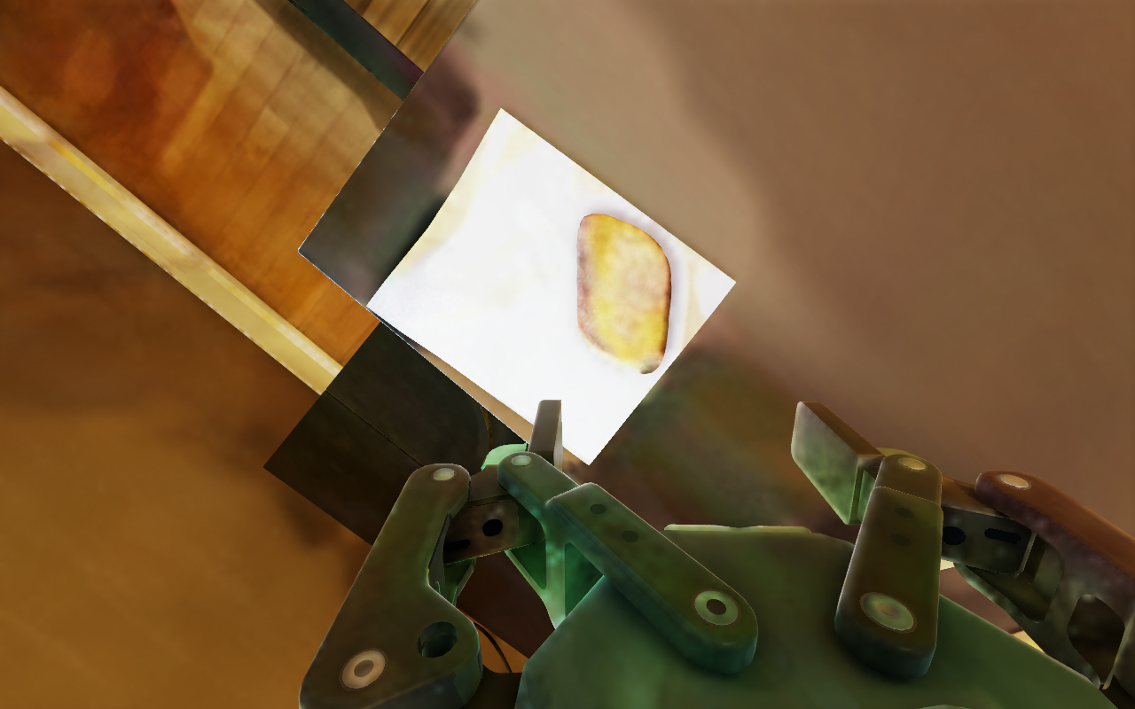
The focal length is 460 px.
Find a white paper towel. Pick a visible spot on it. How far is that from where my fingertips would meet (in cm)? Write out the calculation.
Where the fingertips would meet: at (671, 413), depth ≈ 16.8 cm
White paper towel: at (481, 281), depth ≈ 30.5 cm
Ahead = object depth - fingertip depth = 30.5 - 16.8 = 13.7 cm
Right of the fingertips ≈ -9.5 cm
Down from the fingertips ≈ -7.0 cm
Total distance = √(ahead² + right² + down²) = √(13.7² + (-9.5)² + (-7.0)²) = 18.1 cm
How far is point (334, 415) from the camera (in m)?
0.668
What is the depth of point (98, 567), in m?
0.565
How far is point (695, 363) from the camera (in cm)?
32.1
